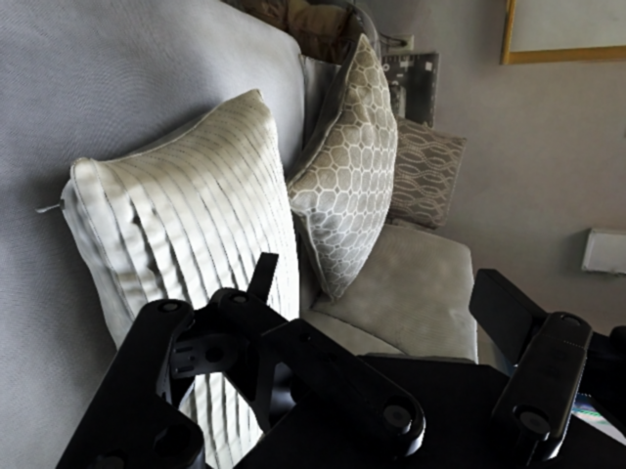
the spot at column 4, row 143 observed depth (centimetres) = 24.3
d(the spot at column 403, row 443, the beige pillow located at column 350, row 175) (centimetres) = 68.7
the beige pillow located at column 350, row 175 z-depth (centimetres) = 72.9
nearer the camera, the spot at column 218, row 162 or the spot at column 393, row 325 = spot at column 218, row 162
